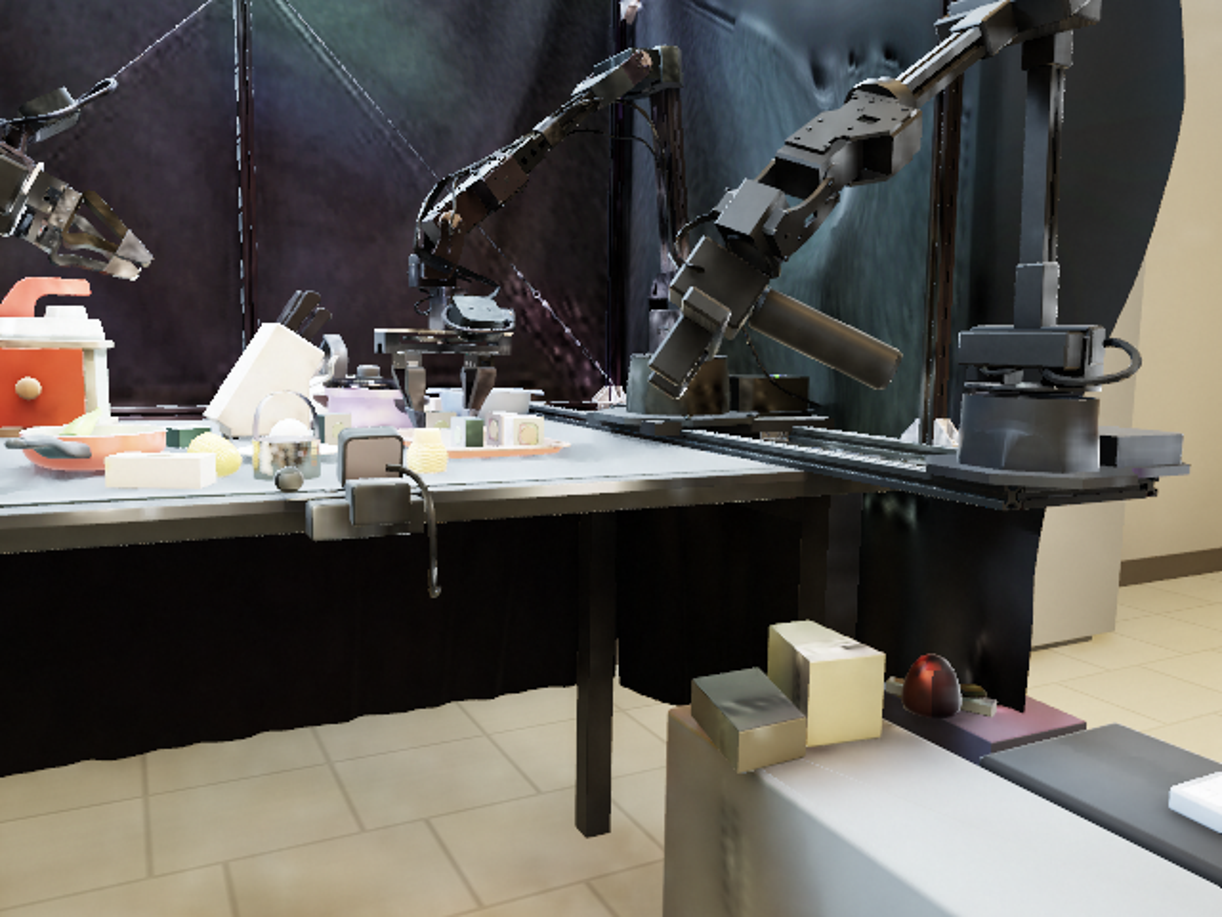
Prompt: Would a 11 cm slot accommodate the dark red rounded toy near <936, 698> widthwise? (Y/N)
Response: Y.

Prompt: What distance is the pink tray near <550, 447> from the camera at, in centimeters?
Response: About 99.7 cm.

